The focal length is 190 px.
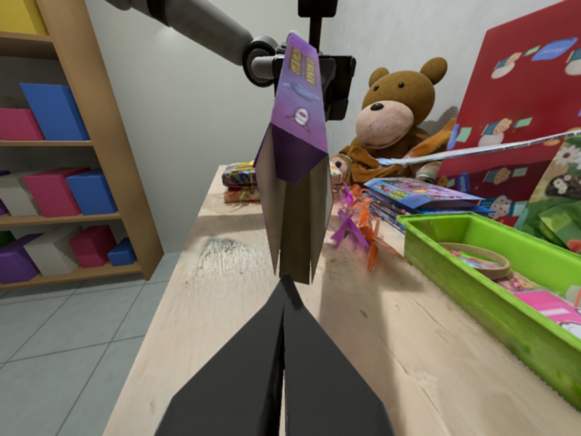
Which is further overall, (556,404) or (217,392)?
(556,404)

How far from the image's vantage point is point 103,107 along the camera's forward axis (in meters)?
1.039

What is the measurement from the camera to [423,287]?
10.20 inches

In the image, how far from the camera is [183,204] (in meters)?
1.501

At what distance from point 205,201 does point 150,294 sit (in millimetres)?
1108

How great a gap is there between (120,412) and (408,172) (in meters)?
0.712

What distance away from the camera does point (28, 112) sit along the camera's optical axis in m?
0.914

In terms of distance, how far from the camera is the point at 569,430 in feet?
0.452

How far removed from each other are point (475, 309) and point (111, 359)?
1.355 meters

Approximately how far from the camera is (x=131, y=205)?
47.89 inches

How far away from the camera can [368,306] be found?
230 millimetres

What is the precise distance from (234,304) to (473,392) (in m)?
0.228

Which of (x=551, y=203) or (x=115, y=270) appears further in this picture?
(x=115, y=270)

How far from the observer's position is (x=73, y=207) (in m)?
1.102

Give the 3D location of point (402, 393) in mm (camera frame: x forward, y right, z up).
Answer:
(155, 89, -140)

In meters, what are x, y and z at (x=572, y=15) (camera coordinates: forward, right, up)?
(0.258, 0.373, 0.268)

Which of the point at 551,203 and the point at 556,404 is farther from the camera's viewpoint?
the point at 551,203
